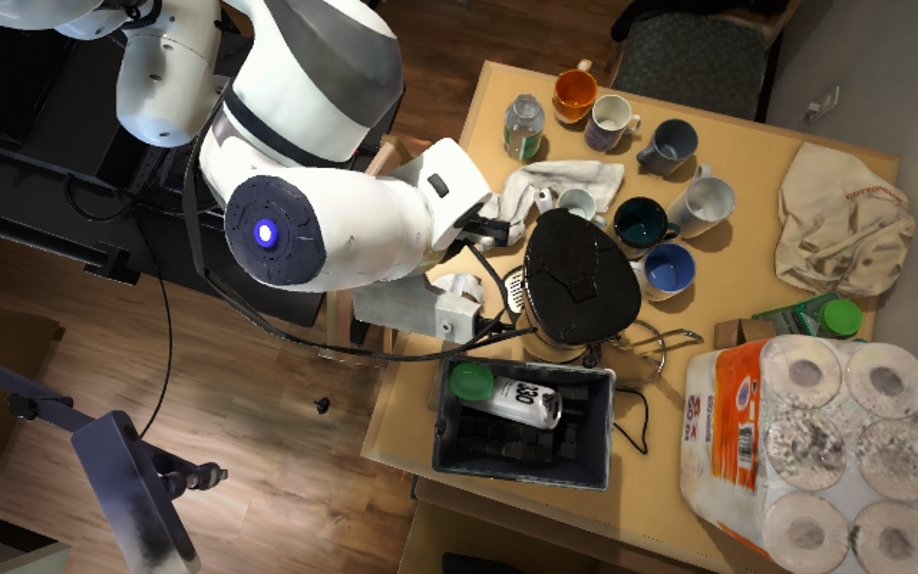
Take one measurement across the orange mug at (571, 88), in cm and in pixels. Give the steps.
True size ≈ 8.9 cm
Opposite edges: (556, 81), (594, 100)
Size in pixels = √((594 − 556)² + (100 − 81)²) = 42 px
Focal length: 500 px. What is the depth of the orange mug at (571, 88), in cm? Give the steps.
Depth = focal length × true size ÷ size in pixels = 500 × 8.9 ÷ 42 = 106.0 cm
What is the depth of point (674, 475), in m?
0.949
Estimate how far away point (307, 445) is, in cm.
175.3
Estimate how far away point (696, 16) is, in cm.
146.6
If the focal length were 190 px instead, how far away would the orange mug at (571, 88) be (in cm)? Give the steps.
Depth = focal length × true size ÷ size in pixels = 190 × 8.9 ÷ 42 = 40.3 cm
